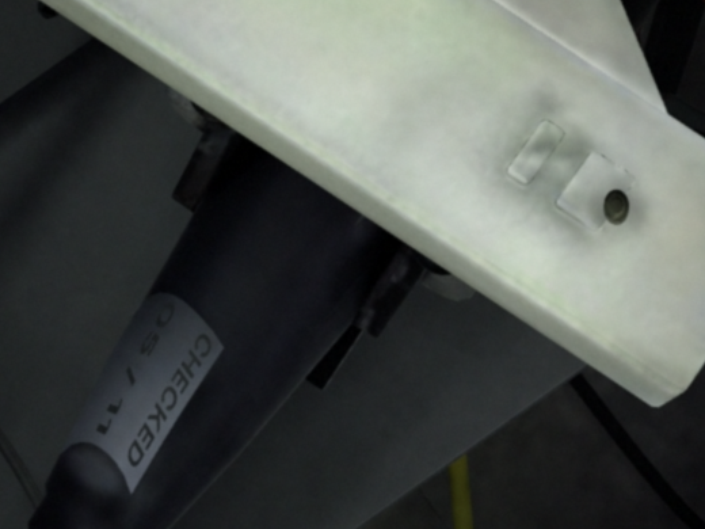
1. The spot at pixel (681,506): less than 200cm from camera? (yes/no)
Yes
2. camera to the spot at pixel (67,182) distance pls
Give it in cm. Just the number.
66.7
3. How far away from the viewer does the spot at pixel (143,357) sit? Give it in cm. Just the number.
59.5
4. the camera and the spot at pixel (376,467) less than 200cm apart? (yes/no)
Yes
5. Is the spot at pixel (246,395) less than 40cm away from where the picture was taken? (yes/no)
No
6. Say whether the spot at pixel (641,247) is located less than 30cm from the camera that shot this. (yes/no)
No
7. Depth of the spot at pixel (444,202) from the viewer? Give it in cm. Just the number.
41.6
